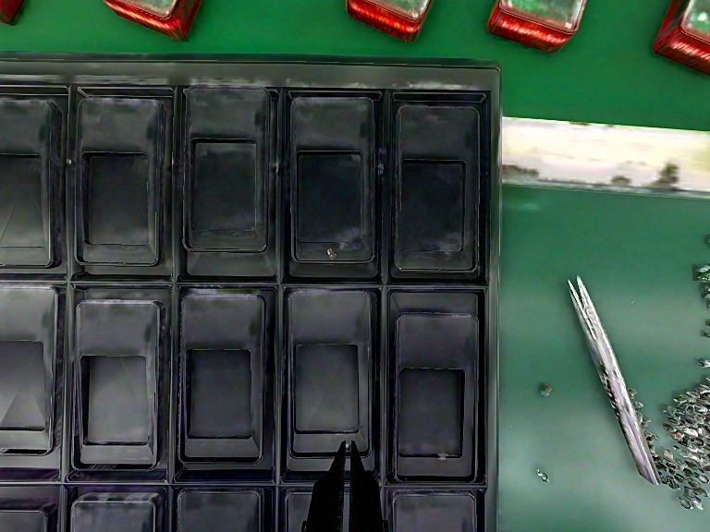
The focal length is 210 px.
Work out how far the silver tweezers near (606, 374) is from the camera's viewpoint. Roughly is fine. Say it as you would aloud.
fourteen centimetres
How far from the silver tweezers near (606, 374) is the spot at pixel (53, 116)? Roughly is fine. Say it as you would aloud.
forty-one centimetres
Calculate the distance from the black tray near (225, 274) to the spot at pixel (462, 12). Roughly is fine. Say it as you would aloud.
twenty-seven centimetres
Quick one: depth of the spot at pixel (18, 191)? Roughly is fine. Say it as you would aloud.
fourteen centimetres
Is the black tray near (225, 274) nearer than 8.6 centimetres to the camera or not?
nope
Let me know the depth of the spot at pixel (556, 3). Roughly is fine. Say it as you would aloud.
sixteen centimetres
